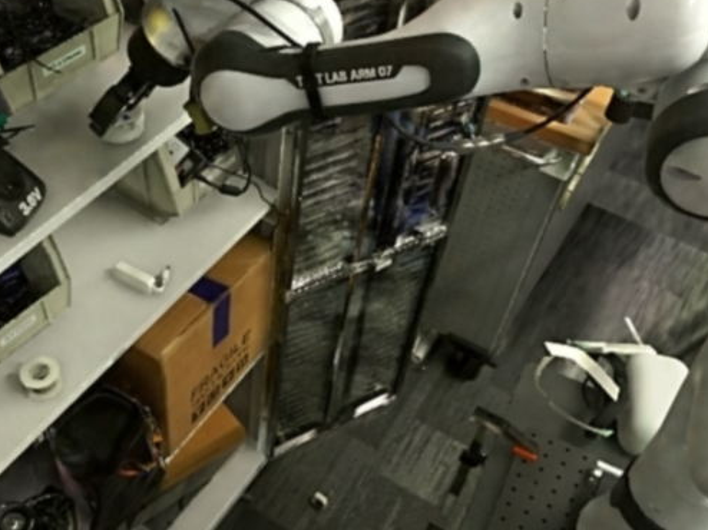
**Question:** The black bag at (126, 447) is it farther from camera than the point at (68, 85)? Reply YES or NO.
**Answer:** YES

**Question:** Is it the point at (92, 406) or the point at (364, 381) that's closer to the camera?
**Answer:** point at (92, 406)

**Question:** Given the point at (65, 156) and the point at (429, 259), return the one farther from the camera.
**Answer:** point at (429, 259)

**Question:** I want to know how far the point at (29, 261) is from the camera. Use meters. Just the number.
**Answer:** 1.10

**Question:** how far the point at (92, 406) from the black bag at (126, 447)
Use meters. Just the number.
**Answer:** 0.09

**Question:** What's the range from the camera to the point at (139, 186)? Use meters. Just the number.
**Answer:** 1.31

